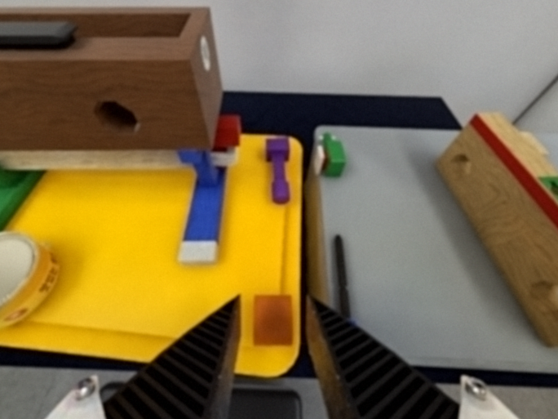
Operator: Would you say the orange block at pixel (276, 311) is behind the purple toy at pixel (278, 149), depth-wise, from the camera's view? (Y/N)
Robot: N.
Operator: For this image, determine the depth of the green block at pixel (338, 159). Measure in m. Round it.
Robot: ~0.26 m.
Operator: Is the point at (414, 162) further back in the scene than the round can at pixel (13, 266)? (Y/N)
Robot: Y.
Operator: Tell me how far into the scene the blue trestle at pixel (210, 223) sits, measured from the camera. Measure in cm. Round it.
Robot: ~23 cm.
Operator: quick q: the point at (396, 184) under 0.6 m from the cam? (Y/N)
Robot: Y.
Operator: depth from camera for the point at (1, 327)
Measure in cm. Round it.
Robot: ~17 cm.
